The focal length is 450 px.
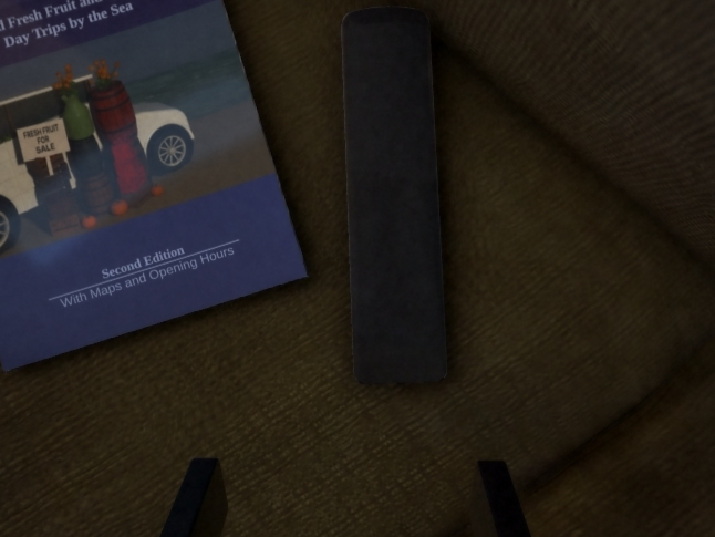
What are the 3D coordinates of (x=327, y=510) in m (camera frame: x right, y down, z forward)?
(-0.015, 0.121, 0.224)

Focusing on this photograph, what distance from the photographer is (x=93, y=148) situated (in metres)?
0.224

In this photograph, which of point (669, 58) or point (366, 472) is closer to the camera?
point (669, 58)

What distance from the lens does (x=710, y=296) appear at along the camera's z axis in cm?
23.4

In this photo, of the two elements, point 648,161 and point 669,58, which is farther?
point 648,161

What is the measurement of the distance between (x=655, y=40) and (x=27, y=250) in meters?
0.271

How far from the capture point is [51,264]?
0.727ft

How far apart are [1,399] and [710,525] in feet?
1.121

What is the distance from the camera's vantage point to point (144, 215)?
0.223 metres

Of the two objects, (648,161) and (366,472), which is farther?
(366,472)

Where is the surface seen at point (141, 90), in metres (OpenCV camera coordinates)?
(-0.106, -0.088, 0.225)

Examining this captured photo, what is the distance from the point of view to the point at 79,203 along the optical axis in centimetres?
22.3

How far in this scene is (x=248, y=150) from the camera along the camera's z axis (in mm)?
222

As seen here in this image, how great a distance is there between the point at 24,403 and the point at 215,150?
15.8 cm

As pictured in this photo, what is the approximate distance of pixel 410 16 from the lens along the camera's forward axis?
22.0 centimetres

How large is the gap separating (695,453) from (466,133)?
191 mm

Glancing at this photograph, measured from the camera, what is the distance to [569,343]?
0.219 meters
